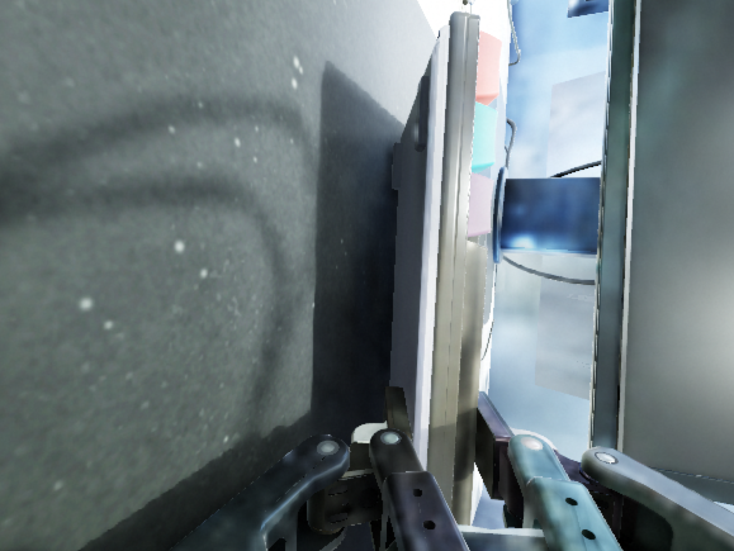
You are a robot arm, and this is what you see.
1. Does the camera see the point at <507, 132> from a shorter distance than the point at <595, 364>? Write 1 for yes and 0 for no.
0
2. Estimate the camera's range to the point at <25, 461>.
6.9 cm
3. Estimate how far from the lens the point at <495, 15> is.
52.1 cm
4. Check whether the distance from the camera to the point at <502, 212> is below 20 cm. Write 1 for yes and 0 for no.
0
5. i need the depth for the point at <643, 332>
37.2 cm
